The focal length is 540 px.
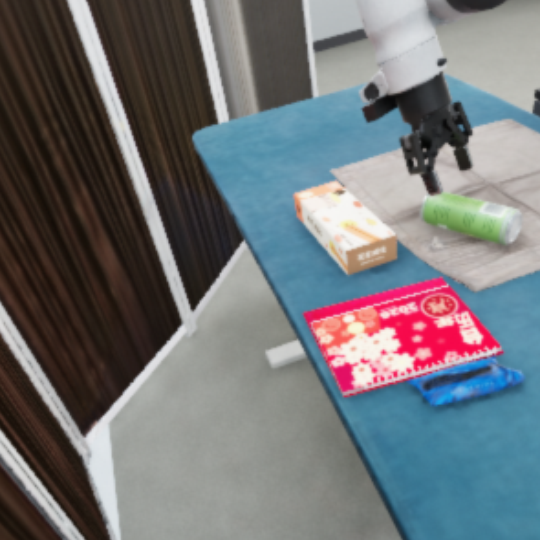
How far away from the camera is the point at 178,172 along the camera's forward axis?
5.856ft

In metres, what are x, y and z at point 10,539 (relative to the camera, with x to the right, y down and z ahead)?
(-0.309, 0.321, 0.616)

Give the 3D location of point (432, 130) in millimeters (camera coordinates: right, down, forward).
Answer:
(244, -205, 834)

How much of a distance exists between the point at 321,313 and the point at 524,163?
547mm

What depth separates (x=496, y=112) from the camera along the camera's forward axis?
126.4 centimetres

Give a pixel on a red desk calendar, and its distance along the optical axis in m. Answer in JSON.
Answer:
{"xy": [376, 328], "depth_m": 0.742}

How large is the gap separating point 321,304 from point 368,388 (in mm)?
185

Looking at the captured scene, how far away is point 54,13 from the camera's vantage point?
50.36 inches

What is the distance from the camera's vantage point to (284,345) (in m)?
1.77

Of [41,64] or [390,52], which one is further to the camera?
[41,64]

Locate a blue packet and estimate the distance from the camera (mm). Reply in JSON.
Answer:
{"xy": [443, 387], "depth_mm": 635}

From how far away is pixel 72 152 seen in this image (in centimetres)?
137.4

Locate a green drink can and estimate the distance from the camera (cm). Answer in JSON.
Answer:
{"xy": [453, 218], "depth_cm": 87.7}

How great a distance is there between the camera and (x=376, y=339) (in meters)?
0.72

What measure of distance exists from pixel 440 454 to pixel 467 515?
7.2 centimetres

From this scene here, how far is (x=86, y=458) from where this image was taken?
1.53m

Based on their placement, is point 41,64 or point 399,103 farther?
point 41,64

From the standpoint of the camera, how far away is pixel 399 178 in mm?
1086

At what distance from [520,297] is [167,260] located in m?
1.21
